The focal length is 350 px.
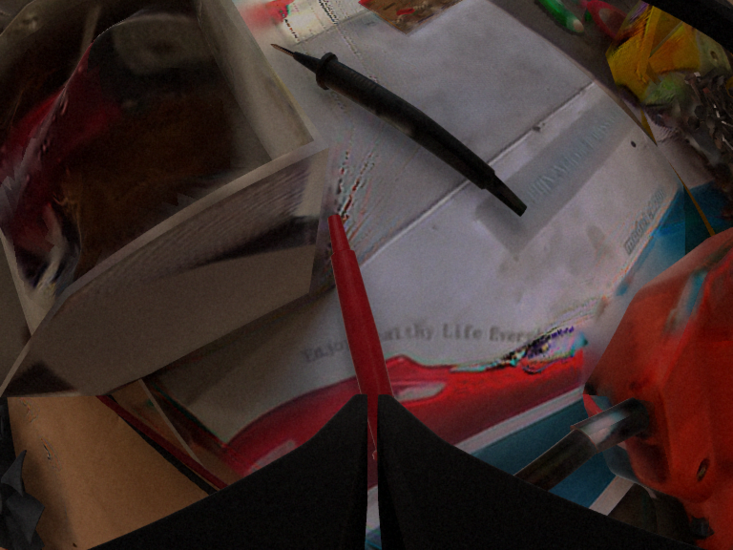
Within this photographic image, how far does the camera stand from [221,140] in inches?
2.82

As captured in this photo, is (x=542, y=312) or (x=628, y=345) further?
(x=542, y=312)

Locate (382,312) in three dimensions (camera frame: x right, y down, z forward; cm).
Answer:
(0.6, 1.4, 13.3)

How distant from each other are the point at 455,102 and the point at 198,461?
19.9 centimetres

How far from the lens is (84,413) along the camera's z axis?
117mm

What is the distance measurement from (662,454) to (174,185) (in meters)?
0.15

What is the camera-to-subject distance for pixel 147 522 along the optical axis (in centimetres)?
10.6

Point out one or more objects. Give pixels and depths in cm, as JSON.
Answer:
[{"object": "red multimeter probe", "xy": [357, 310], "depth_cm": 12.4}, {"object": "green lighter", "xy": [568, 15], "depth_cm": 18.3}, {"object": "black probe", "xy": [345, 74], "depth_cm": 14.2}]

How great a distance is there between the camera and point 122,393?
0.394ft

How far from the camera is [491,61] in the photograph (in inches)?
6.58

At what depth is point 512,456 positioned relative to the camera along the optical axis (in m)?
0.12

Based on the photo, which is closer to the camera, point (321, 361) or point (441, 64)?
point (321, 361)

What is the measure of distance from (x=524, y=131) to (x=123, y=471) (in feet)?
0.81

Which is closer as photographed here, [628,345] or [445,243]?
[628,345]

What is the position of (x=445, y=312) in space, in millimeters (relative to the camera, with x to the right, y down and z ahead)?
(30, 14, 133)

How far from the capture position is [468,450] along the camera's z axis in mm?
120

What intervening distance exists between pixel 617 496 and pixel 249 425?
167mm

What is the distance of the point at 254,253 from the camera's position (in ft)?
0.24
